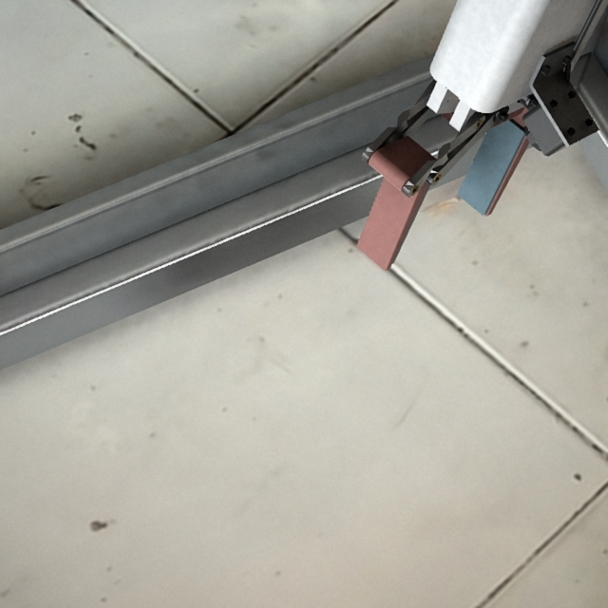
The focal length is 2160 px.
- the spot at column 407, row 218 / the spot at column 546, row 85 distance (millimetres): 95
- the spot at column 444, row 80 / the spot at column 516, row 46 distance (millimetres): 46
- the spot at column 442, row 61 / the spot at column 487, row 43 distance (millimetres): 30
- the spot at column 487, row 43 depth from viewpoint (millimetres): 1017
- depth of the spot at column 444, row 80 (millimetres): 1042
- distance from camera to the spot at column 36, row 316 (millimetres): 1137
